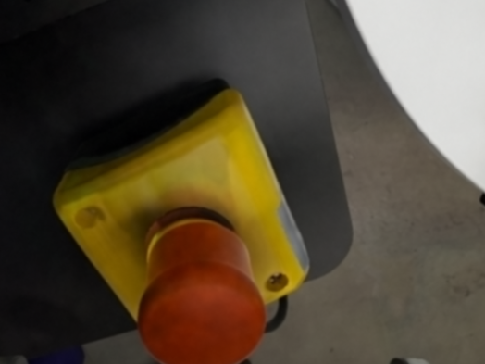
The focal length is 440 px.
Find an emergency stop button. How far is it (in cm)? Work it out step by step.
Position in the image: (215, 313)
Opposite edges: (145, 287), (265, 311)
Apparent size = √((265 − 145)² + (311 − 287)²) = 122 px
True size ≈ 3.4 cm
Distance = focal length × true size / apparent size = 440 × 3.4 / 122 = 12.3 cm
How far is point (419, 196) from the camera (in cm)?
114.0
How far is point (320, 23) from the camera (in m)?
0.958
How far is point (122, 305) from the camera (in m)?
0.243
